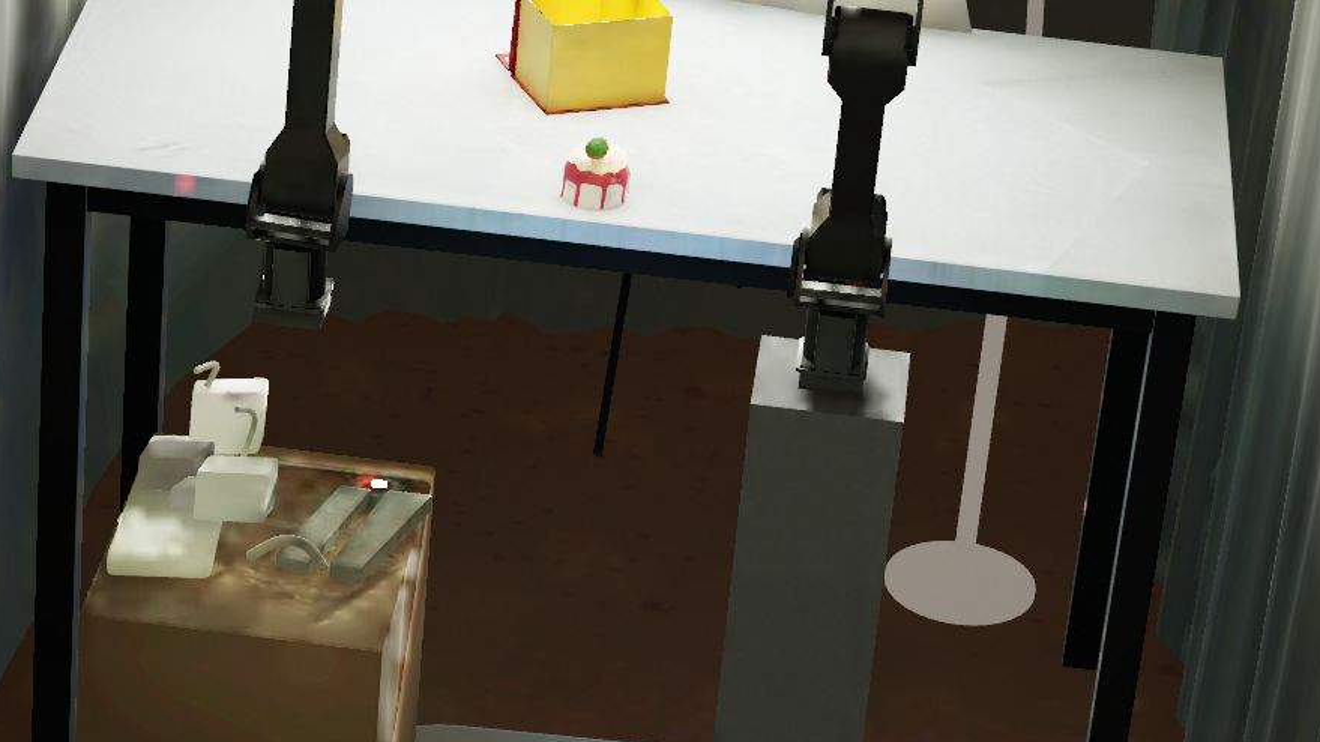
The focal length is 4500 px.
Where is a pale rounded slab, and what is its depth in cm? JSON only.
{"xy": [143, 541], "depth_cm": 409.9}
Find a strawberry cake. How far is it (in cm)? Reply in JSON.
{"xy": [590, 170], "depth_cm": 439.2}
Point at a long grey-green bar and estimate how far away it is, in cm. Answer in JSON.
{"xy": [359, 562], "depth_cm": 412.4}
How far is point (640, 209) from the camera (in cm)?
441.9
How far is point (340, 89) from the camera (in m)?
4.601
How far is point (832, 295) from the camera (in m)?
4.075
